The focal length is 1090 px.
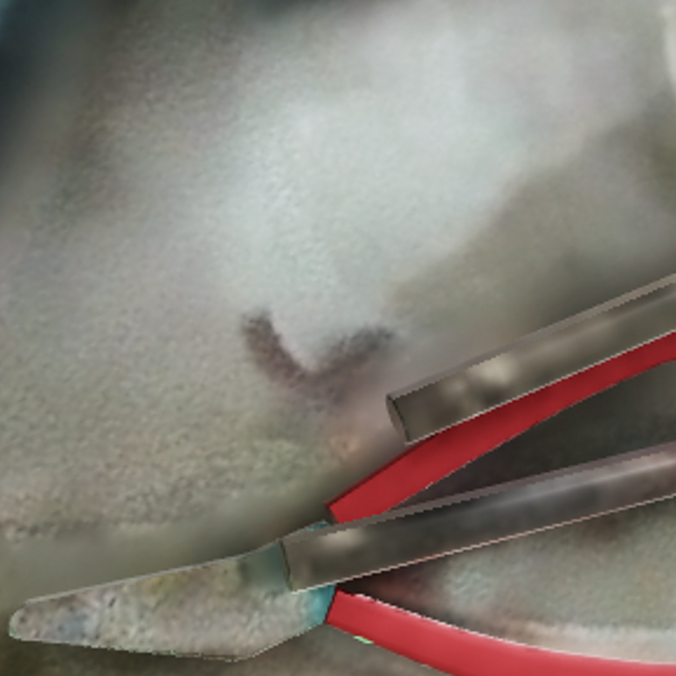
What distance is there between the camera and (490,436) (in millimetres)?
186

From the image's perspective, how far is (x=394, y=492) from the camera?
0.181 m

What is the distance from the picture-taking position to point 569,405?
7.50 inches

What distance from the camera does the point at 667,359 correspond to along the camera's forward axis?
194 mm

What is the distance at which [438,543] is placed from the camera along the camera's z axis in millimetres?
176

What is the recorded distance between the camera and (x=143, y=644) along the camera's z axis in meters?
0.174
